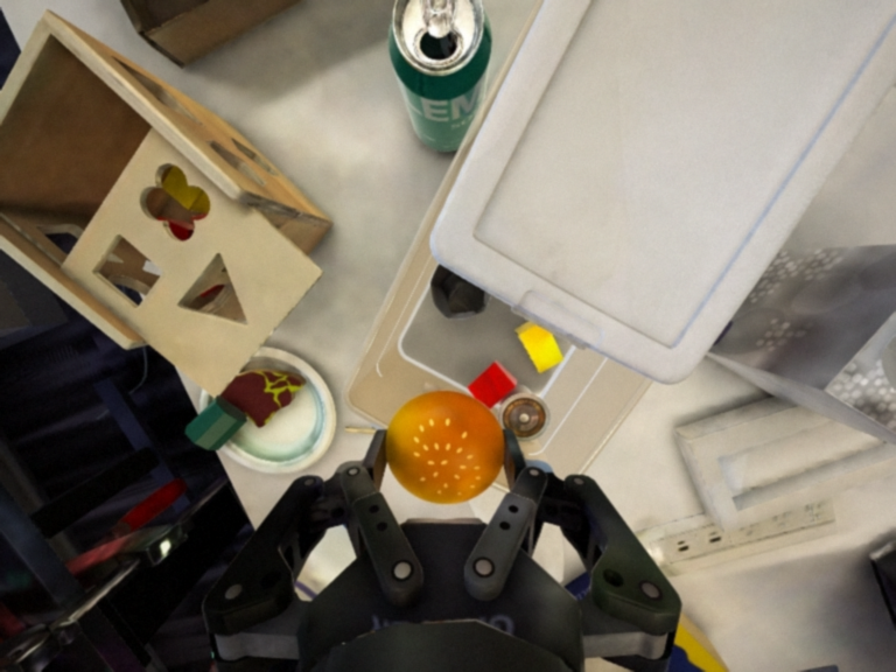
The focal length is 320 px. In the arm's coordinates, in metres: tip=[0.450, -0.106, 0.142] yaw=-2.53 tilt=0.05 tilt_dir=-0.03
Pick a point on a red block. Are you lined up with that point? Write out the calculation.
Red block: pixel (497, 386)
Going straight down, the gripper lands at: (451, 364)
Gap right in the image ≈ 0.047 m
Gap up in the image ≈ -0.012 m
Image right, in the arm's axes = (cos(yaw), sin(yaw)) = (cos(-2.53), sin(-2.53)) = (-0.819, -0.574)
Image up, in the arm's axes = (-sin(yaw), cos(yaw)) = (0.574, -0.819)
Move = gap right × image right + gap up × image up = 0.047 × (-0.819, -0.574) + (-0.012) × (0.574, -0.819) = (-0.045, -0.017) m
Target = tip + move = (0.450, -0.106) + (-0.045, -0.017) = (0.405, -0.123) m
Length of the move = √((-0.045)² + (-0.017)²) = 0.048 m
Lined up (within 0.02 m)? 0.048 ≥ 0.02, so no
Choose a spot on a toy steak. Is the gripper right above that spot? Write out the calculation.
Toy steak: pixel (253, 391)
Going straight down, the gripper lands at: (451, 364)
Gap right in the image ≈ -0.217 m
Gap up in the image ≈ -0.031 m
Image right, in the arm's axes = (cos(yaw), sin(yaw)) = (cos(-2.53), sin(-2.53)) = (-0.819, -0.574)
Image up, in the arm's axes = (-sin(yaw), cos(yaw)) = (0.574, -0.819)
Move = gap right × image right + gap up × image up = -0.217 × (-0.819, -0.574) + (-0.031) × (0.574, -0.819) = (0.160, 0.150) m
Target = tip + move = (0.450, -0.106) + (0.160, 0.150) = (0.610, 0.044) m
Length of the move = √(0.160² + 0.150²) = 0.219 m
Lined up (within 0.02 m)? 0.219 ≥ 0.02, so no
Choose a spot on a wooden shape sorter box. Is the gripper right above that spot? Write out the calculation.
Wooden shape sorter box: pixel (81, 107)
Going straight down, the gripper lands at: (451, 364)
Gap right in the image ≈ -0.243 m
Gap up in the image ≈ 0.206 m
Image right, in the arm's axes = (cos(yaw), sin(yaw)) = (cos(-2.53), sin(-2.53)) = (-0.819, -0.574)
Image up, in the arm's axes = (-sin(yaw), cos(yaw)) = (0.574, -0.819)
Move = gap right × image right + gap up × image up = -0.243 × (-0.819, -0.574) + 0.206 × (0.574, -0.819) = (0.317, -0.029) m
Target = tip + move = (0.450, -0.106) + (0.317, -0.029) = (0.767, -0.135) m
Length of the move = √(0.317² + (-0.029)²) = 0.318 m
Lined up (within 0.02 m)? 0.318 ≥ 0.02, so no
